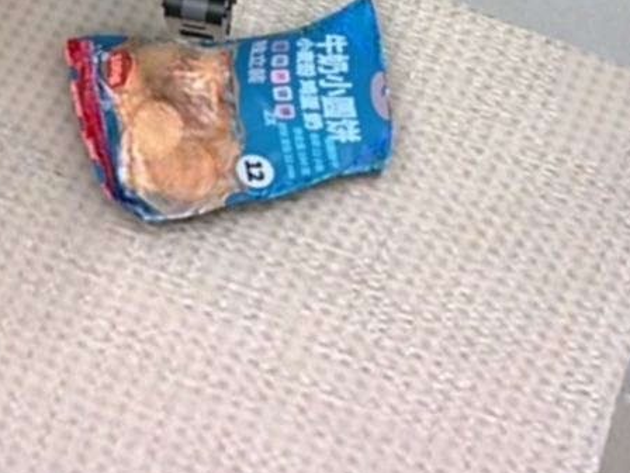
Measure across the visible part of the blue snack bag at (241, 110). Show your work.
Actual size ~ 17.4 cm
Edges: (83, 134), (386, 89)
Size in pixels = sqrt((386 - 83)**2 + (134 - 89)**2) = 306 px
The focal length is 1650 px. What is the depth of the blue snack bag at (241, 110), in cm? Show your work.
Distance from the camera = focal length * actual size / size in pixels = 1650 * 17.4 / 306 = 93.8 cm
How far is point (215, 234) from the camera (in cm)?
92.6
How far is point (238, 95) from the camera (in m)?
0.922
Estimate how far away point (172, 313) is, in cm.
90.5
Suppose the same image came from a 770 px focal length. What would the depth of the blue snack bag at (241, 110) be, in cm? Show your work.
Distance from the camera = focal length * actual size / size in pixels = 770 * 17.4 / 306 = 43.8 cm
